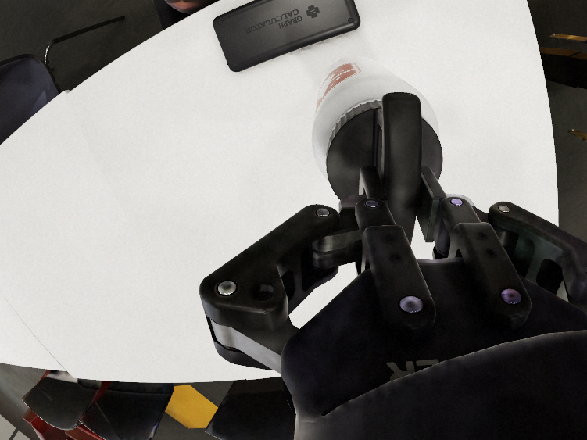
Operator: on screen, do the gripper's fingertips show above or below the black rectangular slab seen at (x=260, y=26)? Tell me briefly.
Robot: The gripper's fingertips appear below the black rectangular slab seen at (x=260, y=26) in the image.
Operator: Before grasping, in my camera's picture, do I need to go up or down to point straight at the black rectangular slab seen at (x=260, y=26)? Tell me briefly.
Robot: Up, in its own frame.
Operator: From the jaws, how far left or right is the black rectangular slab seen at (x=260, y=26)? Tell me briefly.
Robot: About 129 millimeters to the left, I think.
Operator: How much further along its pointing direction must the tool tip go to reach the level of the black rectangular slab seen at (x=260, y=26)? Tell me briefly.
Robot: About 310 millimeters along the axis.
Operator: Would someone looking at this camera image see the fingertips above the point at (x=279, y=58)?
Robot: No.
